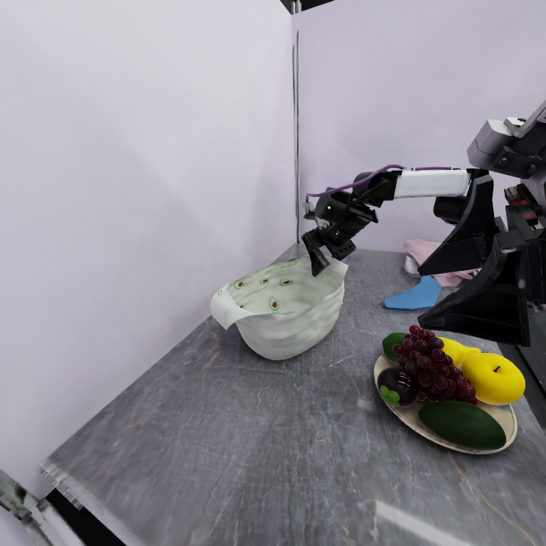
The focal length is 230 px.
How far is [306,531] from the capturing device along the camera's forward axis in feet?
0.91

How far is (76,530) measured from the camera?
0.34 m

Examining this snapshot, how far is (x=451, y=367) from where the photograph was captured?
378 mm

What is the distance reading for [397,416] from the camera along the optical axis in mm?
391

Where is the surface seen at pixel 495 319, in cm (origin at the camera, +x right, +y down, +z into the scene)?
(18.7, 3.9, 19.3)

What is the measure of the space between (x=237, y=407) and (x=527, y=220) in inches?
18.05

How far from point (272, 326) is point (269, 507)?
252 millimetres

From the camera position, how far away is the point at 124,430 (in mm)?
399

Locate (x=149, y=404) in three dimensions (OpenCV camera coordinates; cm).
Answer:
(-23.7, 25.2, 44.1)

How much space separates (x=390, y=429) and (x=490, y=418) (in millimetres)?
134

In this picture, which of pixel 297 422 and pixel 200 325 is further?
pixel 200 325

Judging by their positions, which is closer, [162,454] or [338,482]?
[338,482]

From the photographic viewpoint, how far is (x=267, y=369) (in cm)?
49.8

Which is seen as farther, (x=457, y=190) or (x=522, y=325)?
(x=457, y=190)

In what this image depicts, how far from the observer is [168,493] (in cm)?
31.8

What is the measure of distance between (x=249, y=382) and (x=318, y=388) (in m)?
0.14

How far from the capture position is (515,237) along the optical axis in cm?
15.4
